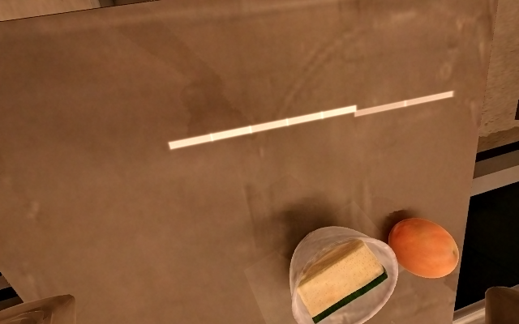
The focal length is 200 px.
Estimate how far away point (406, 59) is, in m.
0.237
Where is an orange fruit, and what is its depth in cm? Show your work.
Pixel: (424, 241)
Endpoints: (411, 272), (436, 223)
Size in the image = sqrt((436 - 411)^2 + (272 - 223)^2) = 55 px
Real size: about 7.2 cm
Depth = focal length * real size / size in the image = 200 * 7.2 / 55 = 26.2 cm
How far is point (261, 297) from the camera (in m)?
0.290
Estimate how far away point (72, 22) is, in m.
0.167
